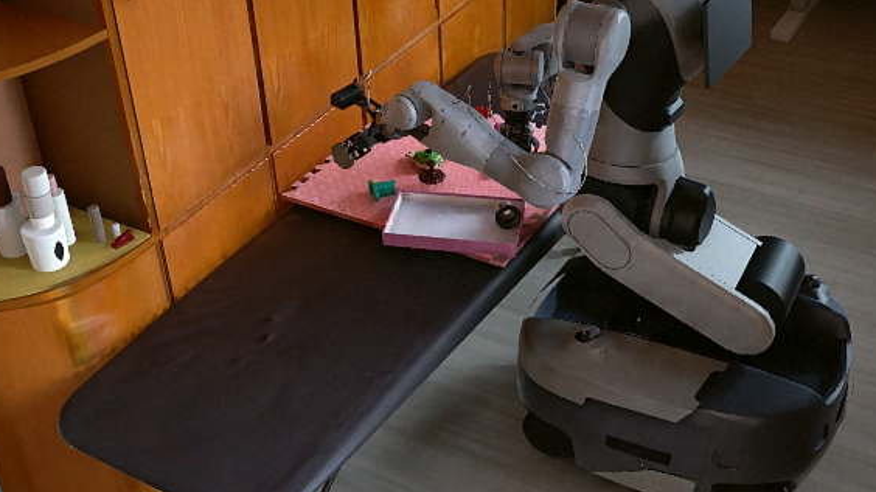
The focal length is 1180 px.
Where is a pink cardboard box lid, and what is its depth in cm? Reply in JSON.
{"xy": [448, 221], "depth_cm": 271.2}
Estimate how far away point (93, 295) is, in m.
2.400
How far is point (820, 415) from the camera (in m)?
2.474
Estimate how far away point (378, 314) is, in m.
2.481
